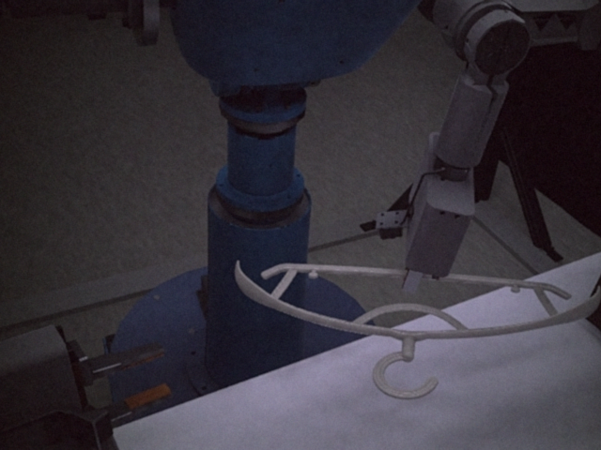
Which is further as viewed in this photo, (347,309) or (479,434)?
(347,309)

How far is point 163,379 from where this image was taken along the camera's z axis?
1.39 metres

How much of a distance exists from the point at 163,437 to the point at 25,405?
0.826 feet

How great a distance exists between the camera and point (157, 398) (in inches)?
26.90

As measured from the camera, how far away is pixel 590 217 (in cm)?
224.4

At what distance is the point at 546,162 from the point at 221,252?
1464mm

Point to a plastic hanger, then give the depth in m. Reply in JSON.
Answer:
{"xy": [409, 348], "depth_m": 0.766}

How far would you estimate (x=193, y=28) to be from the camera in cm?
83.0

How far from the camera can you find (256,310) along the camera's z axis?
1236 mm

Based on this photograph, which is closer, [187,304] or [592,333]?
[592,333]

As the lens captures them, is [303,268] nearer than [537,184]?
Yes

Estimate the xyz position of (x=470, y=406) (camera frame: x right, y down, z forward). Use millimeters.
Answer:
(196, 210, 887)

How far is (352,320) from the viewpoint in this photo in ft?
5.03

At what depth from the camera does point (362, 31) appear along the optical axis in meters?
0.87

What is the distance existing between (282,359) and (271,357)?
24 millimetres

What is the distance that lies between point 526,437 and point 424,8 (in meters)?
0.53

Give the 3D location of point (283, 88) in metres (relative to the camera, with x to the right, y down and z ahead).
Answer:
(-0.024, -0.187, 1.056)

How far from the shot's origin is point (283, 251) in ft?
3.86
